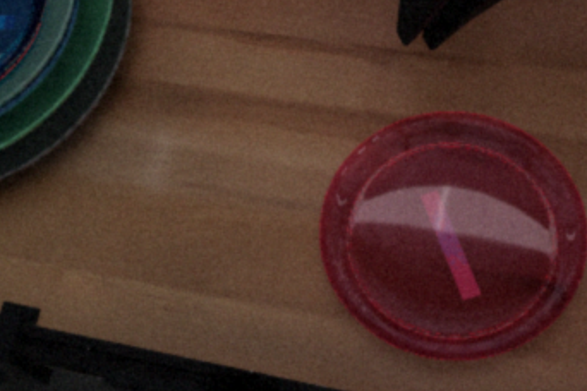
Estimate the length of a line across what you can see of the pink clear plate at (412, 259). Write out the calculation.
Physical size ≈ 15.6 cm
Edge pixels: (453, 111), (453, 359)
Apparent size = 359 − 111 = 248 px
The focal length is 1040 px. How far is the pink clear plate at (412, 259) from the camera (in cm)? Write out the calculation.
Distance from the camera = focal length × physical size ÷ apparent size = 1040 × 15.6 ÷ 248 = 65.4 cm
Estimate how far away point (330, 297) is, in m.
0.633
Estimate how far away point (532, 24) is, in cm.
68.5
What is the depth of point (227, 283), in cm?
64.9
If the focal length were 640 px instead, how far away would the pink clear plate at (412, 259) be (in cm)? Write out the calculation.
Distance from the camera = focal length × physical size ÷ apparent size = 640 × 15.6 ÷ 248 = 40.3 cm
